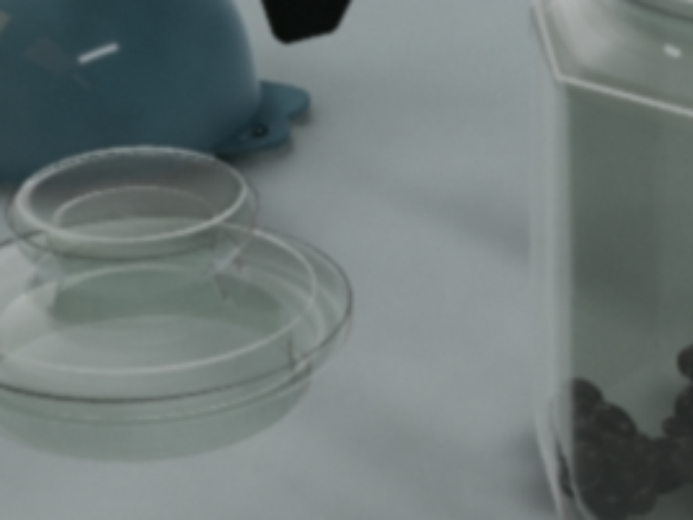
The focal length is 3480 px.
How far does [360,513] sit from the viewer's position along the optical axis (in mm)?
744

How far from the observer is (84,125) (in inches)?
35.41

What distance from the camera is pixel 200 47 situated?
2.998ft

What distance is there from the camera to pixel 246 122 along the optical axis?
932 millimetres

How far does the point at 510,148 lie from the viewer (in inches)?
36.24

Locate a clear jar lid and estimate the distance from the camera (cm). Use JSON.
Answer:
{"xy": [89, 324], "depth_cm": 76.9}

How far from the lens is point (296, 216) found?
0.885 metres

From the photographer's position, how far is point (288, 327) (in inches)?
30.38
